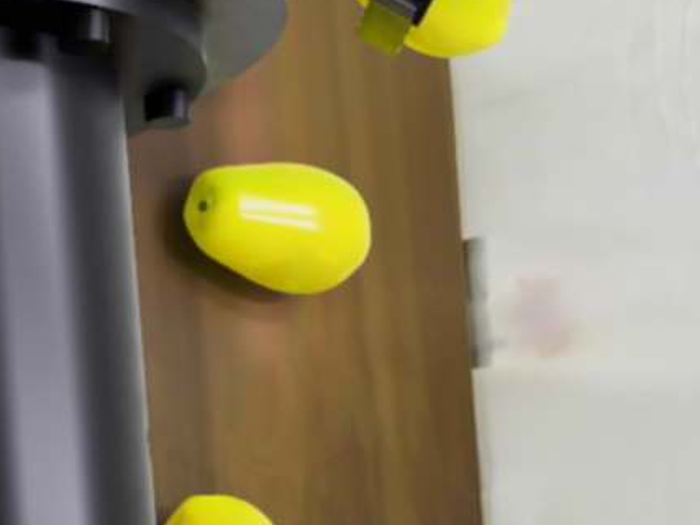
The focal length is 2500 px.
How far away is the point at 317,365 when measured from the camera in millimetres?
1374

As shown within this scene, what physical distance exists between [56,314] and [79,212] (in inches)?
0.89

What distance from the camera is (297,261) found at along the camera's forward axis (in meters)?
1.30

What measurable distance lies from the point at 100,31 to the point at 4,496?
0.296ft

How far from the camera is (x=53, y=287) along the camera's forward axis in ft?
1.56

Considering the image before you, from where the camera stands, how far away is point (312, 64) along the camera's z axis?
1.43 m

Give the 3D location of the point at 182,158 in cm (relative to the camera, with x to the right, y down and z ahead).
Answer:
(-8.9, -5.5, 133.1)

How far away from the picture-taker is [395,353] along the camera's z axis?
4.680 feet

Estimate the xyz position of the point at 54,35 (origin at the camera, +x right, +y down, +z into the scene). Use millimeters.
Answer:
(-58, -44, 490)

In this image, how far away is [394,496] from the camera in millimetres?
1398

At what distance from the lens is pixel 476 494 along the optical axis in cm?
145.2

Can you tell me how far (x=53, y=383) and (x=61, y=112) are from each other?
55 millimetres

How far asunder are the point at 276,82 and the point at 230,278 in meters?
0.13

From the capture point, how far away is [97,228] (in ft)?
1.61

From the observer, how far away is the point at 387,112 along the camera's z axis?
4.822ft

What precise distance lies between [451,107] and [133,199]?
0.29 metres

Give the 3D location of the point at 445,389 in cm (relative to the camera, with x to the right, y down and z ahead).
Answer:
(5.5, 7.4, 145.2)
